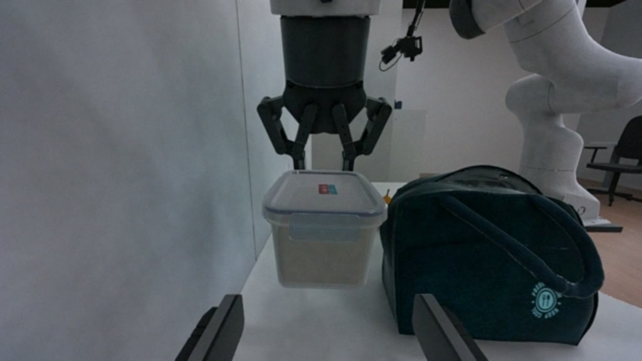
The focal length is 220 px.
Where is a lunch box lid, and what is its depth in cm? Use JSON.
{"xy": [329, 210], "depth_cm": 14.2}
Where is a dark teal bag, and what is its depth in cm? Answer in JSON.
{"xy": [533, 286], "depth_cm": 24.5}
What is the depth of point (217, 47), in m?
0.271
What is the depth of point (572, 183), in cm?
55.5
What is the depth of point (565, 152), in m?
0.537
